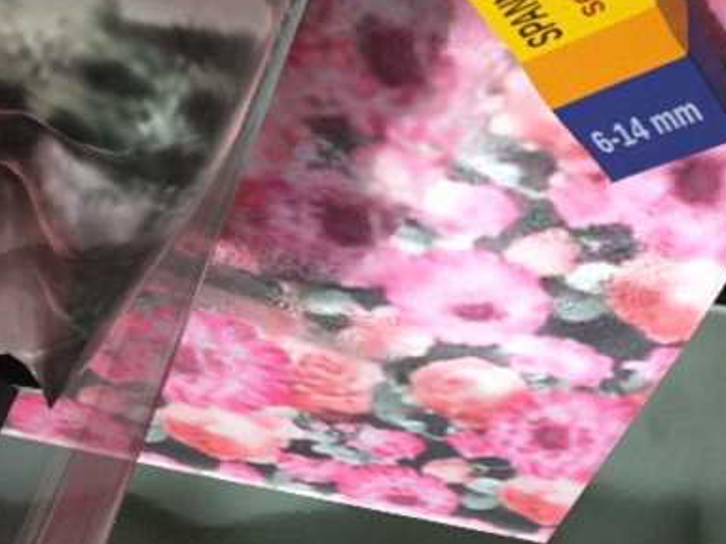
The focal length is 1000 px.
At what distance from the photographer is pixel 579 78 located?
0.231 meters

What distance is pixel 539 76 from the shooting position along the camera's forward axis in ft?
0.764

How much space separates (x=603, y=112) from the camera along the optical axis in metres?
0.238

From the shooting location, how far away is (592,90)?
0.233 m

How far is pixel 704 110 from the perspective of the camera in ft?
0.758

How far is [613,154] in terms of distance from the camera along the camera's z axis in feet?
0.816

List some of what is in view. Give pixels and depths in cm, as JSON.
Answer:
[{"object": "cardboard box", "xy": [654, 95], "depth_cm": 23.1}]

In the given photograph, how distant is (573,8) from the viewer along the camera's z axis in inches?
8.50
